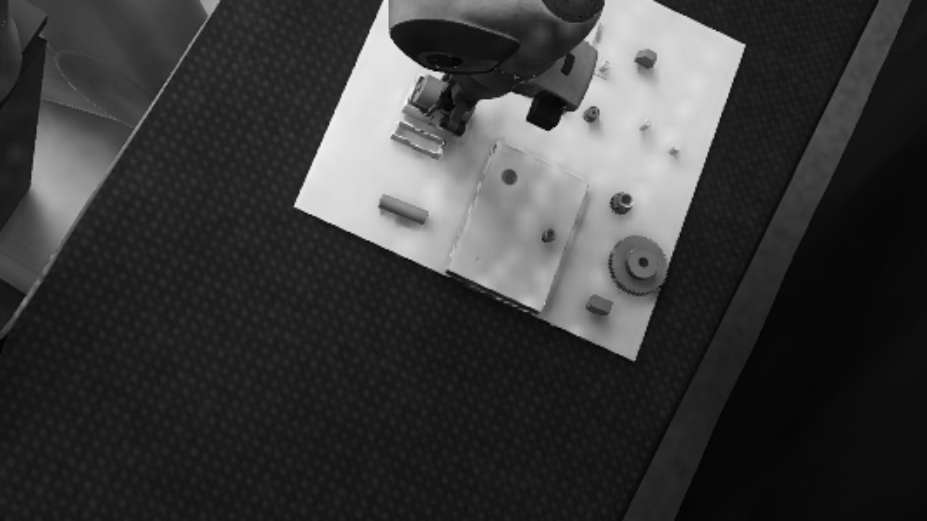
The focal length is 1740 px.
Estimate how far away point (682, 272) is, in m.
1.825
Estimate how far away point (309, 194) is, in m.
1.756
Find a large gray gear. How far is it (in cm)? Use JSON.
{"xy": [633, 255], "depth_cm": 178.9}
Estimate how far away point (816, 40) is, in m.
1.932
